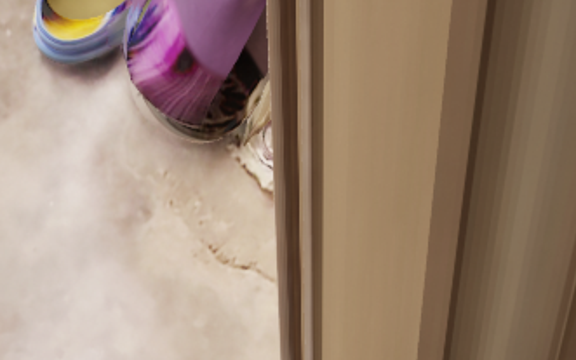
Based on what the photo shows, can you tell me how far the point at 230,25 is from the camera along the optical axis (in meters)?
2.176

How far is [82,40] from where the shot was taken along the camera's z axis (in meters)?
2.212

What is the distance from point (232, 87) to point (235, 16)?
0.064 m

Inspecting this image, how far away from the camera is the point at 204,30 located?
215.8 centimetres

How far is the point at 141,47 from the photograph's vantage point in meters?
2.149

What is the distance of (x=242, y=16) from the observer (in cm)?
218.9

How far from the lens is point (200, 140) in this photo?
2182 mm

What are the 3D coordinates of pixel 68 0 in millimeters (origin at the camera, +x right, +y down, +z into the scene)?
(-191, -156, 2248)

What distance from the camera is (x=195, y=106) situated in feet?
7.123

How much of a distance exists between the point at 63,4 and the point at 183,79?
0.534 feet

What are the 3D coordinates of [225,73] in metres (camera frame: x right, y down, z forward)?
(-0.053, -0.089, 2.174)

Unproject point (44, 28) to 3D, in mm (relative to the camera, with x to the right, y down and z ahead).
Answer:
(-208, -130, 2208)

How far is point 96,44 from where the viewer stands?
87.57 inches

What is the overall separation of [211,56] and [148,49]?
0.175 feet

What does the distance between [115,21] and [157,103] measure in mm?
95

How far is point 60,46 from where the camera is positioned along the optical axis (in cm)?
221.4
